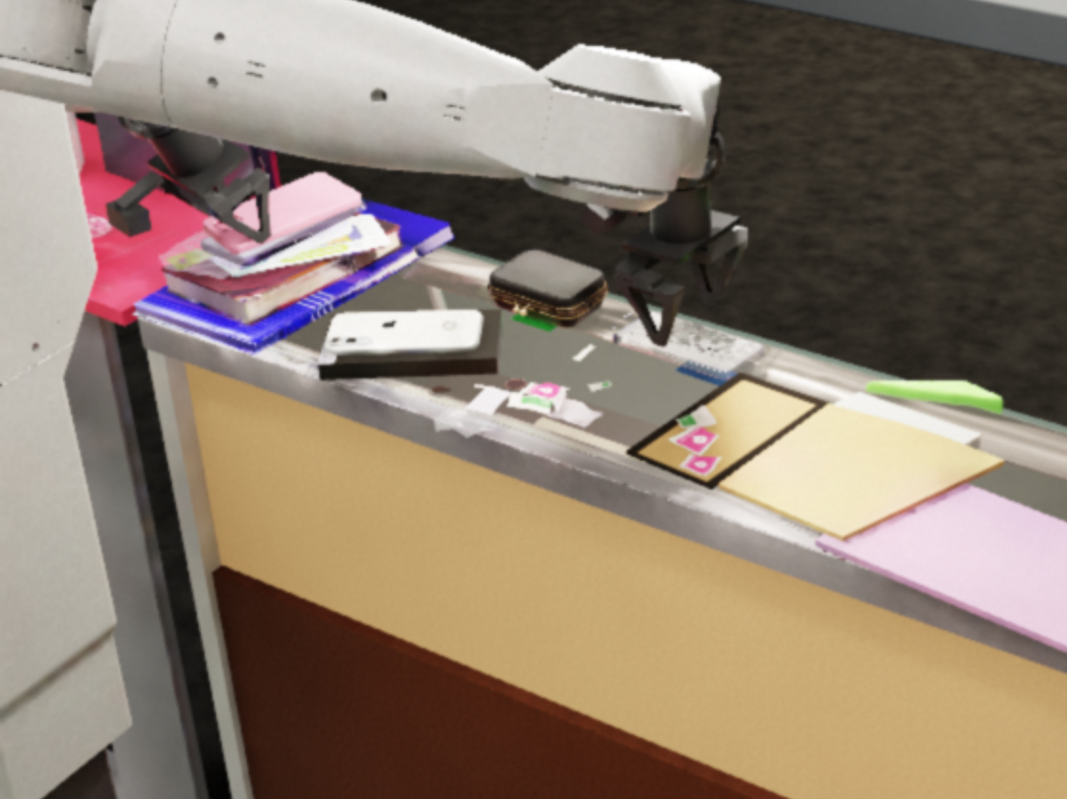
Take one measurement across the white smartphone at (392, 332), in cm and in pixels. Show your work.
Real size ≈ 15.0 cm
Endpoints: (327, 334), (481, 330)
Apparent size = √((481 − 327)² + (334 − 330)²) = 154 px
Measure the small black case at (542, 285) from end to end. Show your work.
Real size ≈ 11.6 cm
Endpoints: (493, 269), (600, 305)
Apparent size = √((600 − 493)² + (305 − 269)²) = 113 px
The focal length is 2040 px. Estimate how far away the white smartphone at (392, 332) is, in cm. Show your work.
Depth = focal length × real size ÷ apparent size = 2040 × 15.0 ÷ 154 = 198.7 cm
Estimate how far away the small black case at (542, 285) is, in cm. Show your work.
Depth = focal length × real size ÷ apparent size = 2040 × 11.6 ÷ 113 = 209.4 cm
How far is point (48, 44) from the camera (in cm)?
140.2
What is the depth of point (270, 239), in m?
2.06
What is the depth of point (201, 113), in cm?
139.0
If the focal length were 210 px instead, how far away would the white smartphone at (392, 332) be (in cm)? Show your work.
Depth = focal length × real size ÷ apparent size = 210 × 15.0 ÷ 154 = 20.5 cm
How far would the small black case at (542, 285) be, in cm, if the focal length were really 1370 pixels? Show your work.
Depth = focal length × real size ÷ apparent size = 1370 × 11.6 ÷ 113 = 140.6 cm
